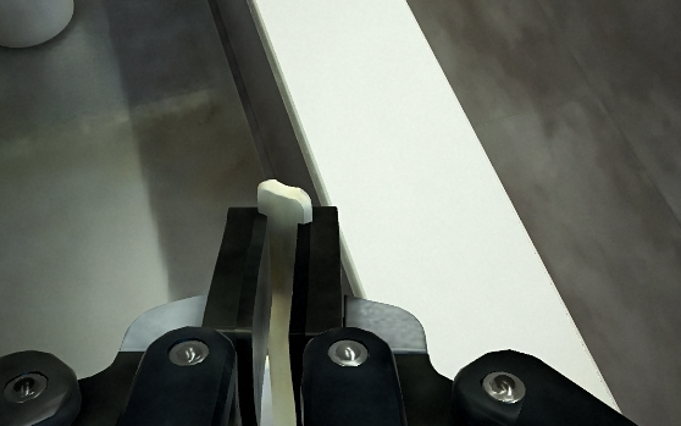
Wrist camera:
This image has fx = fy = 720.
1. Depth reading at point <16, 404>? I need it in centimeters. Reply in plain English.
The camera is 8.3 cm from point <16, 404>.
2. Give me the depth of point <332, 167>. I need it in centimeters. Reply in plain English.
I'd say 36.2 cm.
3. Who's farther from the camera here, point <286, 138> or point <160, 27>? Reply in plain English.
I think point <160, 27>.
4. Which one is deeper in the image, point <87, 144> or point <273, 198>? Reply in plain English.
Point <87, 144> is further.
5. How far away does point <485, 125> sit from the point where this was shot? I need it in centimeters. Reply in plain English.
I'd estimate 145.1 cm.
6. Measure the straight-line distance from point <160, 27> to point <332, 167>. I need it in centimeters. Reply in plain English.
I'd say 34.1 cm.
